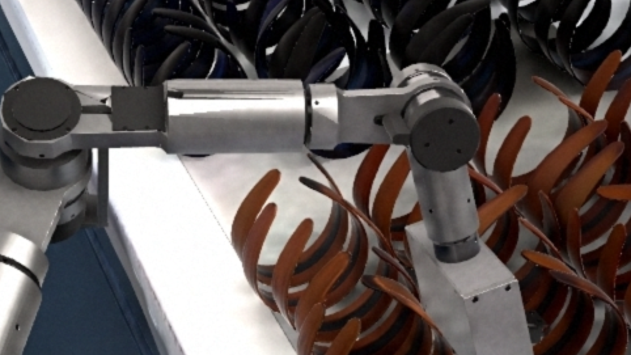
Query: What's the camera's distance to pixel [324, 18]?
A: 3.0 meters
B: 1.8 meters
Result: B
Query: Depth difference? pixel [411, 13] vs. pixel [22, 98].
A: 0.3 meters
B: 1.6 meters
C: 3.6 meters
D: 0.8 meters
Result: D
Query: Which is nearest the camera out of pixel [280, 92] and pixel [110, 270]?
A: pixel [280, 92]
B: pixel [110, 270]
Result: A
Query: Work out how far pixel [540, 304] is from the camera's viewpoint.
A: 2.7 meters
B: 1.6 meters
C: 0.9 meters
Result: B
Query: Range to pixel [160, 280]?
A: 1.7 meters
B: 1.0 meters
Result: A
